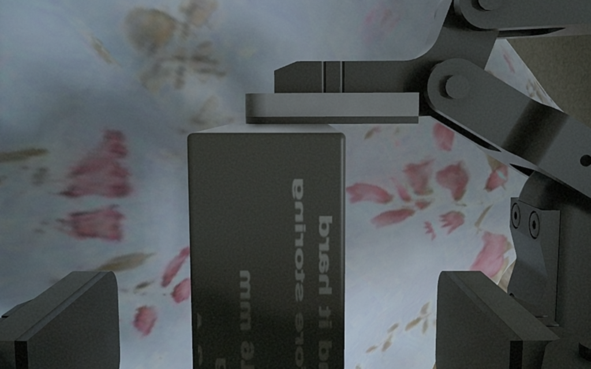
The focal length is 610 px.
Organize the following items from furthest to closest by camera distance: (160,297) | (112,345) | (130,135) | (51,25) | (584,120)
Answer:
(584,120) > (160,297) > (130,135) > (51,25) > (112,345)

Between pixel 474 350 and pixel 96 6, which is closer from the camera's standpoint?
pixel 474 350

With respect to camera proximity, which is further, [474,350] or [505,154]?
[505,154]

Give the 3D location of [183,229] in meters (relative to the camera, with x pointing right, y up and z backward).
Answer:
(-0.048, -0.019, -0.263)

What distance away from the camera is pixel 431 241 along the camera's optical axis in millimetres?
323

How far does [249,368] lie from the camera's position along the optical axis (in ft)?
0.294

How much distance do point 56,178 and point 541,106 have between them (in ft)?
0.591

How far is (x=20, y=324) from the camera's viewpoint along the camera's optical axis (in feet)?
0.269

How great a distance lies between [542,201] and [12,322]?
10.9 centimetres

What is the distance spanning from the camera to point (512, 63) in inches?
12.78

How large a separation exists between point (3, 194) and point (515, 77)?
25.5cm

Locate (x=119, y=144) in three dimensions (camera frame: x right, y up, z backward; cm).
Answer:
(-7.0, 1.6, -24.3)

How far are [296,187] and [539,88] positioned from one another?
0.293m

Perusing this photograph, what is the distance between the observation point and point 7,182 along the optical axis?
227 mm

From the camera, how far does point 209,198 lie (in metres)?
0.086

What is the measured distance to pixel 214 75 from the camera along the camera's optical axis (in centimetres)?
25.4

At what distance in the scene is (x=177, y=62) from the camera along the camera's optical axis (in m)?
0.246

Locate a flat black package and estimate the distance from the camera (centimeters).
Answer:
(278, 226), 8.7 centimeters
